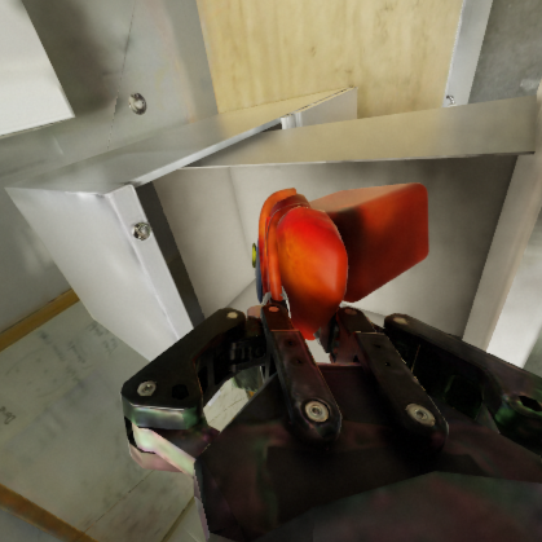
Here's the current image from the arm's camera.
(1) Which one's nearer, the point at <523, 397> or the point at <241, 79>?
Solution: That's the point at <523, 397>.
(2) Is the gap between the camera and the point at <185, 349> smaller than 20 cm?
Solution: Yes
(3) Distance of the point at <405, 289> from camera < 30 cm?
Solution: No
